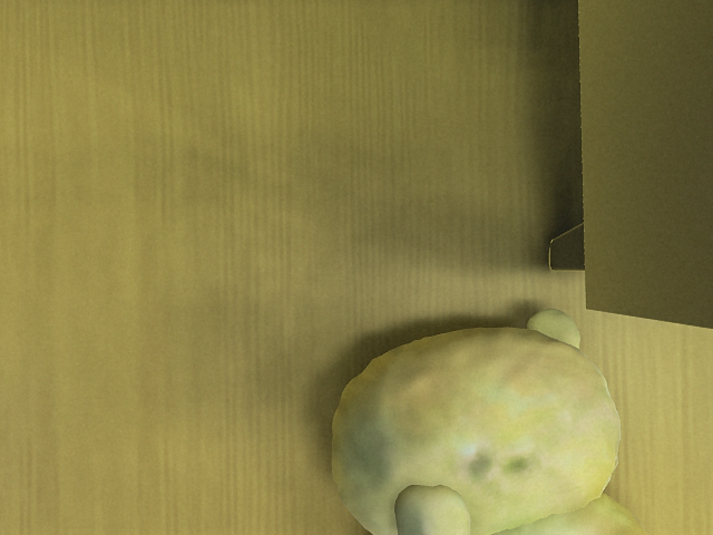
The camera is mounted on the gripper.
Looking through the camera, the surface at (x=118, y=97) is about 15.3 inches away.
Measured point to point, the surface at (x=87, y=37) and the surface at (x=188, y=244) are 5.2 inches apart.
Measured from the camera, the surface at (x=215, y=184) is 15.3 inches away.
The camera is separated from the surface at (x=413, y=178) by 15.3 inches.
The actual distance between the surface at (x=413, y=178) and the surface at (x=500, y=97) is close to 2.7 inches.
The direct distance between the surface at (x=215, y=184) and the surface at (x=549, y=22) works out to 8.4 inches.
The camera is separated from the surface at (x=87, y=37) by 15.3 inches.
